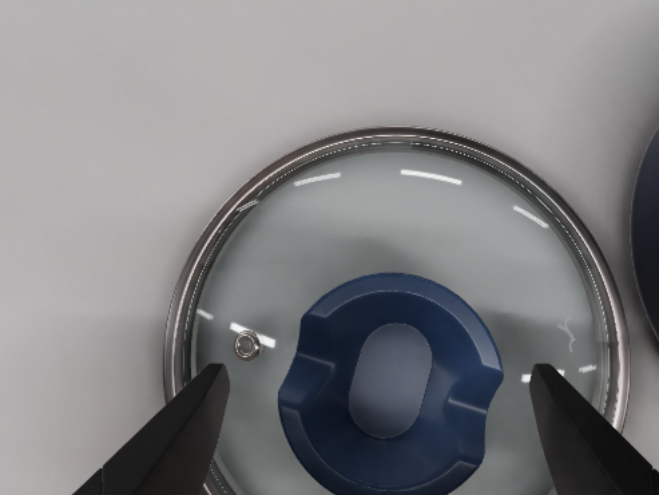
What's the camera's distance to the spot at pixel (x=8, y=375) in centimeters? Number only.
18.4

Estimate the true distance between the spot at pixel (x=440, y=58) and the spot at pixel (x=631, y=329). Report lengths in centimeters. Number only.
13.4

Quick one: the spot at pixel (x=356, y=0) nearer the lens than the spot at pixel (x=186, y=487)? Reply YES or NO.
NO

